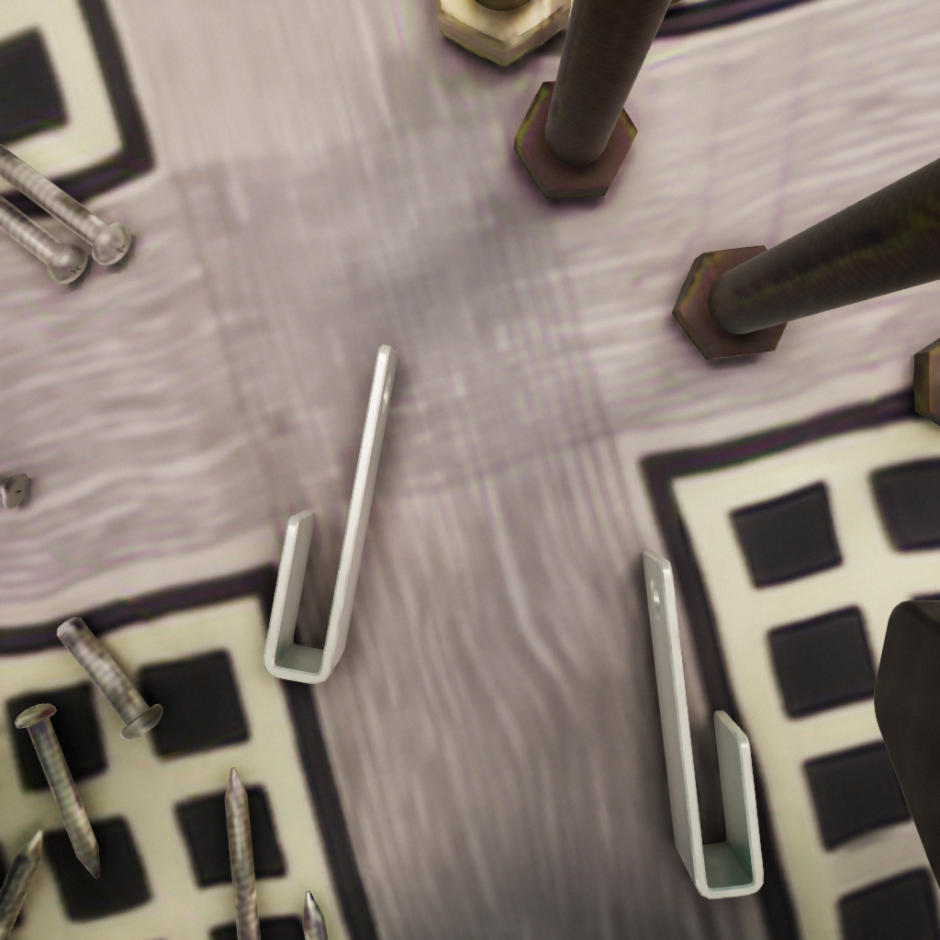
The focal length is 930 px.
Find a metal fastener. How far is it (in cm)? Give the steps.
Location: (132, 711)
Opposite edges: (56, 629), (149, 730)
Span in pixels = √((149 - 56)² + (730 - 629)²) = 137 px
Actual span ≈ 1.9 cm
Depth = focal length × actual span / span in pixels = 930 × 1.9 / 137 = 12.9 cm
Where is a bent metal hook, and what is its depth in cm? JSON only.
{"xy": [315, 662], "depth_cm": 12.6}
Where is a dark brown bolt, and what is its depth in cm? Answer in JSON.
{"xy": [608, 45], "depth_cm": 8.5}
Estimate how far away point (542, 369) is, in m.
0.132
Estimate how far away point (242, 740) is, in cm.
13.4
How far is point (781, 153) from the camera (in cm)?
13.0
